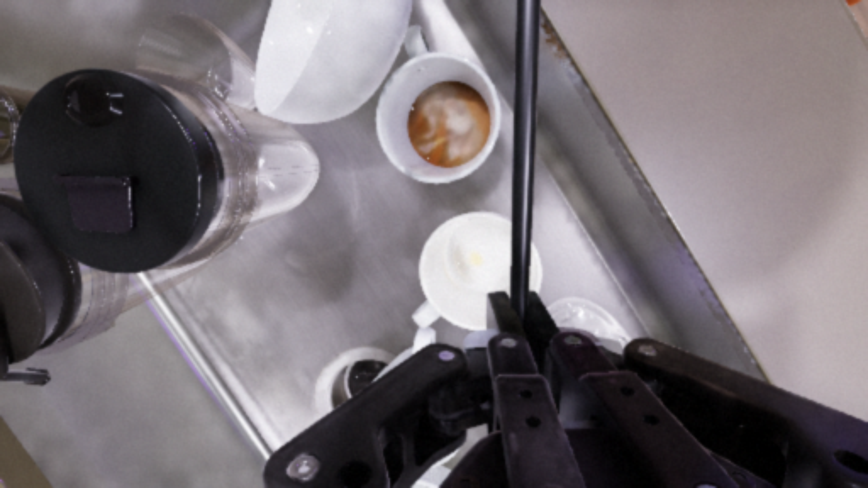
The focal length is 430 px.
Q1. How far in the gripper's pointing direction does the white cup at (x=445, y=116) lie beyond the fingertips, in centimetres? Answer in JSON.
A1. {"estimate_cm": 21.8}

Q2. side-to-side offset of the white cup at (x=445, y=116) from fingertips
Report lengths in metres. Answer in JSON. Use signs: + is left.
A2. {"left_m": 0.017}

